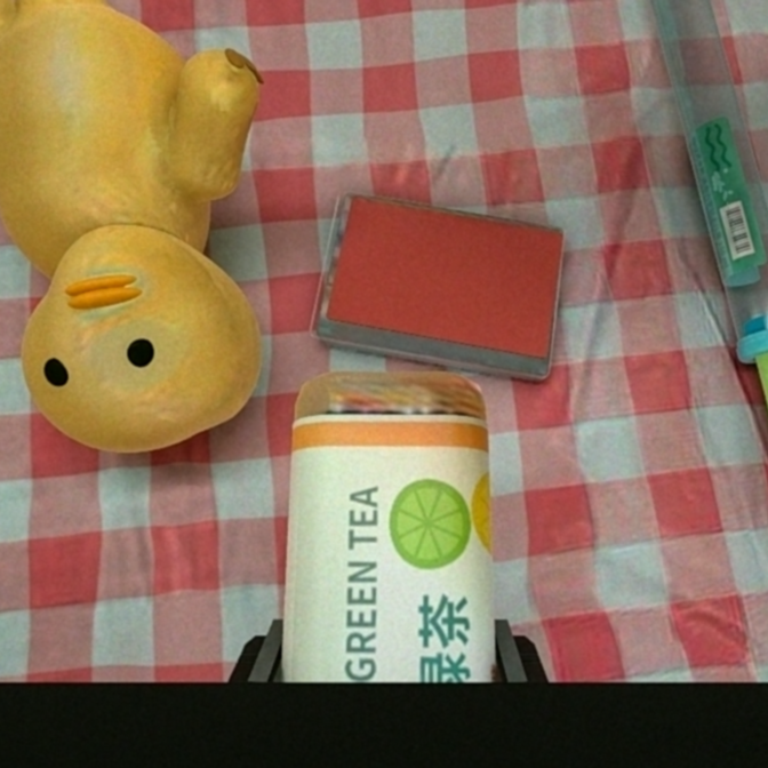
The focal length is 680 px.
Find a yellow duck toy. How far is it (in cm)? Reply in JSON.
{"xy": [113, 236], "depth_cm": 25.7}
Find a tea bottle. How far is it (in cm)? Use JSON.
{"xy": [400, 454], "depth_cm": 19.0}
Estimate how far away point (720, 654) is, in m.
0.32
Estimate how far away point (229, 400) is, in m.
0.28
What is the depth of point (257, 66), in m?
0.39
